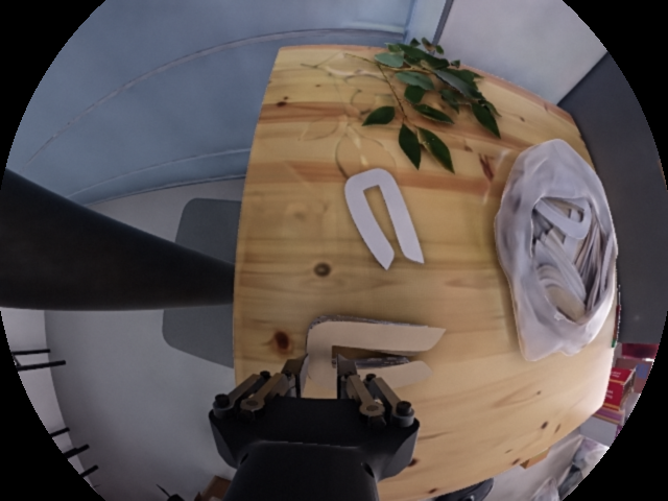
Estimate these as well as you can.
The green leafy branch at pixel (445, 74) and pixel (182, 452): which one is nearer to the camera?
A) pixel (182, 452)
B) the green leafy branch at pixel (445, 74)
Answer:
B) the green leafy branch at pixel (445, 74)
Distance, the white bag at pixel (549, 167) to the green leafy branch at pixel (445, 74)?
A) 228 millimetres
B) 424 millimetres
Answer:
A) 228 millimetres
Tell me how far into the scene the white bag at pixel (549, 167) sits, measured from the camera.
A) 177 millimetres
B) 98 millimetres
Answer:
A) 177 millimetres
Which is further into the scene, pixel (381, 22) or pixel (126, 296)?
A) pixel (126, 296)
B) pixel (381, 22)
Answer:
B) pixel (381, 22)
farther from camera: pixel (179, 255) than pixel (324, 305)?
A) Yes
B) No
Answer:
A) Yes
